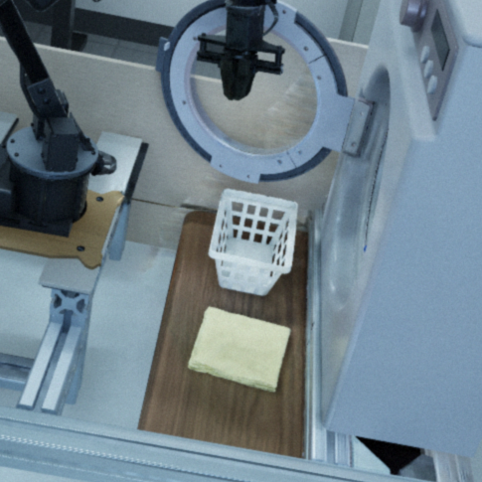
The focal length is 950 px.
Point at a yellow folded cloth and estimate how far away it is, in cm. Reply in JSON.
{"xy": [242, 352], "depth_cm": 107.5}
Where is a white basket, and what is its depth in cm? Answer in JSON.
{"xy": [241, 261], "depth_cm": 113.7}
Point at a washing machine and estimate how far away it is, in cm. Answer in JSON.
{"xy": [480, 89], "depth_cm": 75.9}
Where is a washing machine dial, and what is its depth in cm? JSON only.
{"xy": [410, 0], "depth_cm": 90.8}
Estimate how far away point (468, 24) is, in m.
0.753
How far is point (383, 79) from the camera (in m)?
1.069
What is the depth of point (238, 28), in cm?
101.2
